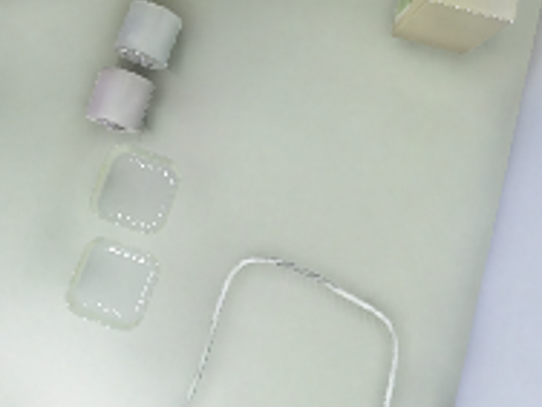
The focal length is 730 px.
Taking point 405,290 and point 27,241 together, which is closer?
point 27,241

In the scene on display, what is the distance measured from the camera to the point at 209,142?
1.417 feet

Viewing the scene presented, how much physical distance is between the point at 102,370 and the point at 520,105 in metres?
0.298

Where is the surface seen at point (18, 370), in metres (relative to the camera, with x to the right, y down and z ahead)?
(-0.140, 0.092, 0.410)

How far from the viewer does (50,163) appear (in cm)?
41.9

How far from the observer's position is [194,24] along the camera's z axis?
0.435 metres

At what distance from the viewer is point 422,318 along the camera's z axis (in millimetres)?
443

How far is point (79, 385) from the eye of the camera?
0.414 meters

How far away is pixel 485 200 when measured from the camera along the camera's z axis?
1.487ft

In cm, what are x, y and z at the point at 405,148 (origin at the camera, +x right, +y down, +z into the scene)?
(8.2, -3.4, 44.8)

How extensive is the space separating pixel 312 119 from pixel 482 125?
10.7cm

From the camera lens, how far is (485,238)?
1.482 feet

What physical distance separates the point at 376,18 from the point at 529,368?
0.220 metres

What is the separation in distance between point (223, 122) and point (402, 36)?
0.122 meters

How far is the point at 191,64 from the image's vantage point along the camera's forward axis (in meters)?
0.433
